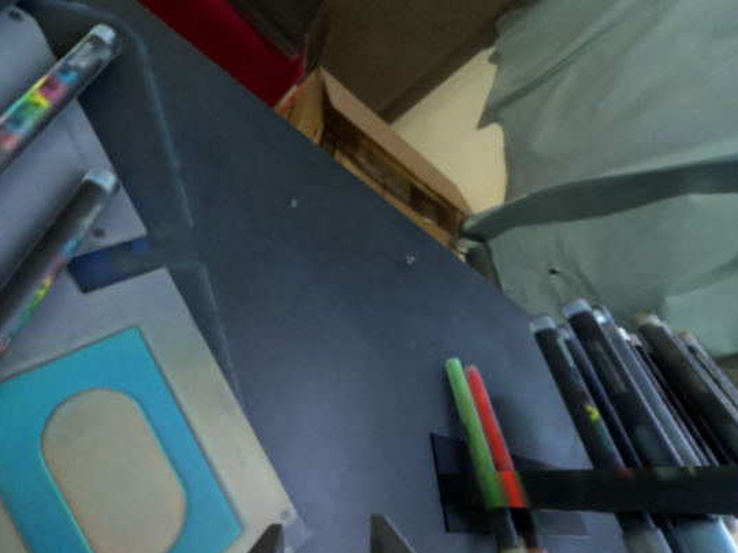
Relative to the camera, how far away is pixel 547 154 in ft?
2.994

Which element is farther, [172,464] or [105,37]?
[105,37]

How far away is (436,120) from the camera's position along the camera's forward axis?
1394 millimetres

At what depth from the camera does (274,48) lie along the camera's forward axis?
80.8 cm

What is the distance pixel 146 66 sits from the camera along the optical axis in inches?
7.28

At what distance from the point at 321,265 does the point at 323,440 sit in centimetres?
8.2

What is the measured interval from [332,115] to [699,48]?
2.038 feet

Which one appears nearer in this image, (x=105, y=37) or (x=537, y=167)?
(x=105, y=37)

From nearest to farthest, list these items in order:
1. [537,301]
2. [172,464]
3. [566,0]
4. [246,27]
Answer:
1. [172,464]
2. [537,301]
3. [246,27]
4. [566,0]

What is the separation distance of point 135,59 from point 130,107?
0.026 metres

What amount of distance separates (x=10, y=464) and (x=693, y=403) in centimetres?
25.8

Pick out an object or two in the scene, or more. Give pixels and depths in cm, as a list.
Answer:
- green pen (472, 432): 22.0 cm

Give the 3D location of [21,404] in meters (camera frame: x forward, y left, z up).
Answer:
(0.113, 0.097, -0.036)

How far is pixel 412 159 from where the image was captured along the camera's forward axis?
926 mm

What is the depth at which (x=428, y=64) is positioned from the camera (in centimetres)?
138.0

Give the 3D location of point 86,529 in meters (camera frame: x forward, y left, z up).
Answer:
(0.114, 0.079, -0.071)

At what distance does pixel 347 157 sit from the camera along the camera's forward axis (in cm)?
83.1

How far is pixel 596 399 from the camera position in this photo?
20.1cm
